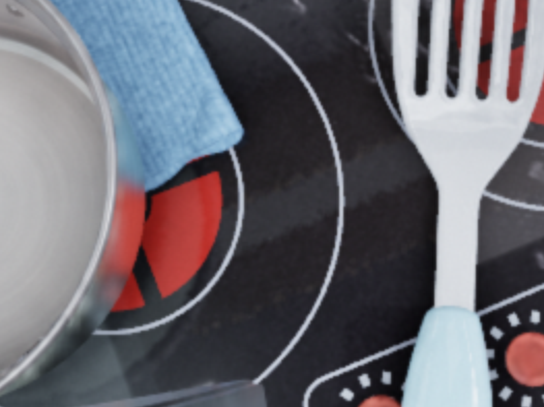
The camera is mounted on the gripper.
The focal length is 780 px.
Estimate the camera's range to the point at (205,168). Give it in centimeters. 19 cm
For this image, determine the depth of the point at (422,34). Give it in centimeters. 19 cm
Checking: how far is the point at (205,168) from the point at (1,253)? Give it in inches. 2 in
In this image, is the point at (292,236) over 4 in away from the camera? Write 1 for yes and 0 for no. 1
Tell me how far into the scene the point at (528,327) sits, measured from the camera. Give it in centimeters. 17 cm
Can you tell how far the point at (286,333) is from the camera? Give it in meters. 0.18 m
